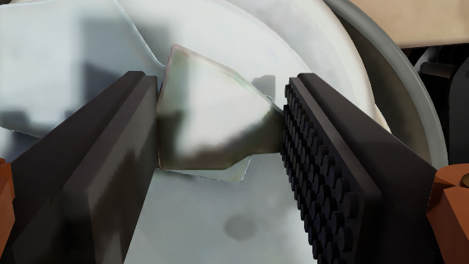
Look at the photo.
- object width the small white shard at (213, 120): 3cm
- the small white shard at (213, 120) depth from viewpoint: 11cm
